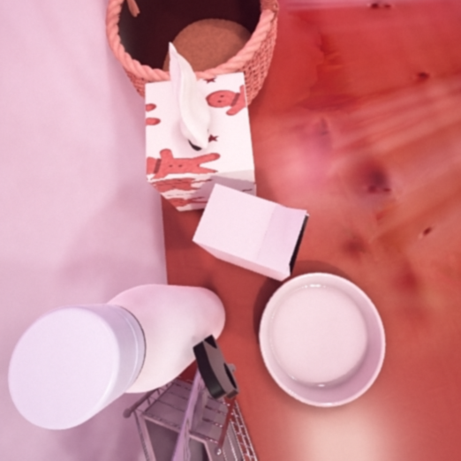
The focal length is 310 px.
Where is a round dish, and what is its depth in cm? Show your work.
Position in the image: (298, 336)
Endpoints: (259, 340), (384, 340)
Span in pixels = 384 - 259 = 125 px
Actual span ≈ 13.8 cm
Depth = focal length × actual span / span in pixels = 310 × 13.8 / 125 = 34.2 cm
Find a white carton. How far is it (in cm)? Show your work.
Position in the image: (251, 225)
Endpoints: (201, 217), (299, 247)
Span in pixels = √((299 - 201)² + (247 - 217)²) = 102 px
Actual span ≈ 8.8 cm
Depth = focal length × actual span / span in pixels = 310 × 8.8 / 102 = 26.7 cm
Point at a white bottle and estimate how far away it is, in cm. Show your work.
Position in the image: (161, 324)
Endpoints: (161, 284), (179, 373)
Span in pixels = √((179 - 161)² + (373 - 284)²) = 91 px
Actual span ≈ 6.1 cm
Depth = focal length × actual span / span in pixels = 310 × 6.1 / 91 = 20.8 cm
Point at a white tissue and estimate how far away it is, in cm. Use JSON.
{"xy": [185, 78], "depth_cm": 25.8}
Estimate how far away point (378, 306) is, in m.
0.384
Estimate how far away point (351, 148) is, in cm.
44.0
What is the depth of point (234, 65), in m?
0.338
